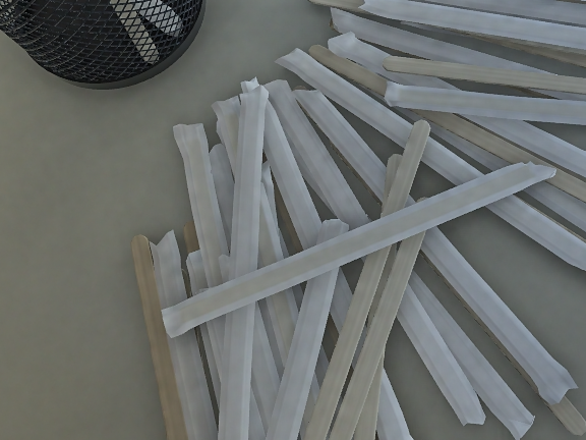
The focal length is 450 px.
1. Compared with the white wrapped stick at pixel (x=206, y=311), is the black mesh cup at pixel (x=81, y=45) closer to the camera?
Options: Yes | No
No
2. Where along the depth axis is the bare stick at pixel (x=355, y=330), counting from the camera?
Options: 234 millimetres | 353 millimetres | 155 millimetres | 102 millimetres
155 millimetres
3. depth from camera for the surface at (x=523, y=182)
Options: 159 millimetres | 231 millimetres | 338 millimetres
159 millimetres
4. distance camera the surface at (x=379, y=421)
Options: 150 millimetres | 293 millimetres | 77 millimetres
150 millimetres
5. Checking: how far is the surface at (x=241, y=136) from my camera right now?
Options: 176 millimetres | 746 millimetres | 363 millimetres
176 millimetres
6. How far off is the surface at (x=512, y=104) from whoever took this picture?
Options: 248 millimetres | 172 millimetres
172 millimetres
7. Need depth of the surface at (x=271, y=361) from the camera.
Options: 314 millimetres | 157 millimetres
157 millimetres
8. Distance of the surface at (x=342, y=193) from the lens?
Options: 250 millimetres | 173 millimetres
173 millimetres
